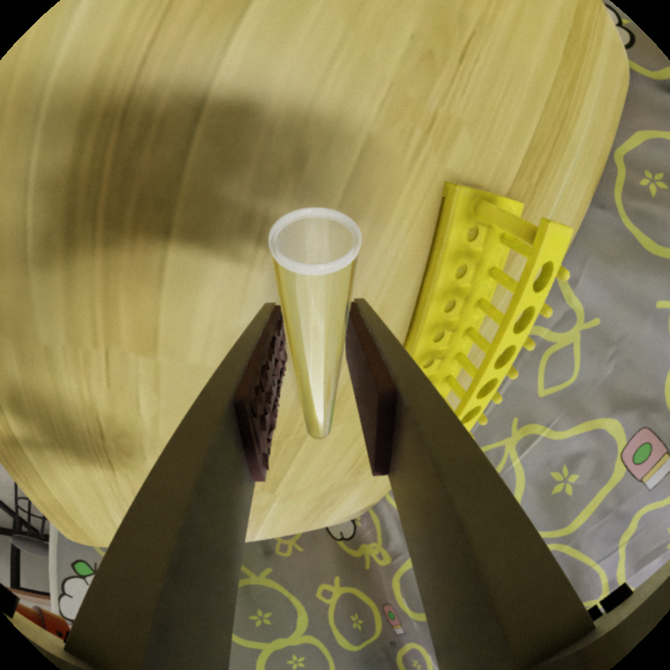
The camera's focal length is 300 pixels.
Which lies at a shorter distance from the camera: the yellow test tube rack near <440, 325> or the clear test tube near <308, 283>? Answer in a sentence.
Answer:
Measured from the camera, the closer of the yellow test tube rack near <440, 325> and the clear test tube near <308, 283> is the clear test tube.
What's the distance from my viewpoint to point <199, 117>? Answer in a sentence.
Answer:
The camera is separated from point <199, 117> by 0.103 m.
Tell me whether point <381, 620> is closer to the camera than point <413, 153>. True or false?
Answer:
false
What's the distance from my viewpoint to point <523, 71>? Answer in a sentence.
Answer:
From the lens, point <523, 71> is about 0.130 m away.
Which would the camera see as farther away: point <321, 25> or point <82, 313>? Answer in a sentence.
Answer:
Seen from the camera, of point <321, 25> and point <82, 313> the further one is point <82, 313>.
So how far is the clear test tube near <308, 283> from point <523, 71>? Answer in a sentence.
Answer:
distance from the clear test tube near <308, 283> to point <523, 71> is roughly 0.251 m
need distance the yellow test tube rack near <440, 325> to point <199, 117>
Answer in a sentence.
Answer:
Going straight from the yellow test tube rack near <440, 325> to point <199, 117> covers 0.225 m.
how far between point <273, 17> and point <82, 313>
Answer in a sentence.
Answer:
Measured in 3D, the distance from point <273, 17> to point <82, 313> is 0.189 m.
